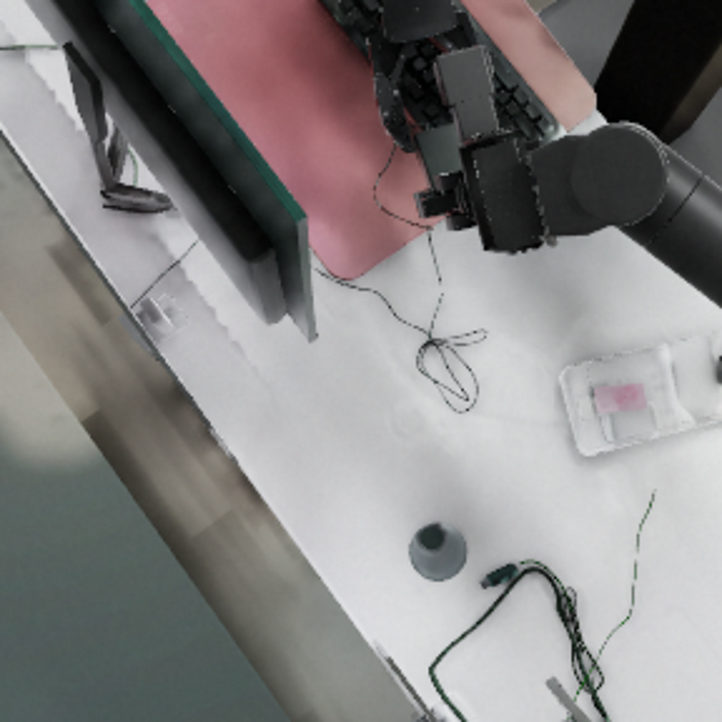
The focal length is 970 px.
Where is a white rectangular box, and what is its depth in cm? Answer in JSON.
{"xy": [695, 394], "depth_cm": 113.7}
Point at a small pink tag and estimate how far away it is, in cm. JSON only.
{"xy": [633, 402], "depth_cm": 112.8}
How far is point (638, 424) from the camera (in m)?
1.13
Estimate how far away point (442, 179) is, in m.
0.89
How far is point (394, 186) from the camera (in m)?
1.19
